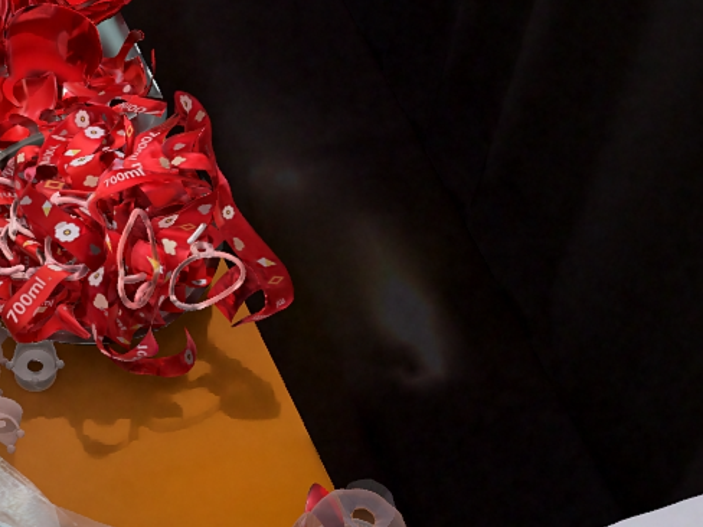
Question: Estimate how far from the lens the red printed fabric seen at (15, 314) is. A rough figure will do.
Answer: 5 ft

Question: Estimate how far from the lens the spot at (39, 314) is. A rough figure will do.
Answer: 5 ft

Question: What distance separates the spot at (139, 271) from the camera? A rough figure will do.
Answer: 5 ft

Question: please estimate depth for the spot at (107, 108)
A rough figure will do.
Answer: 5 ft

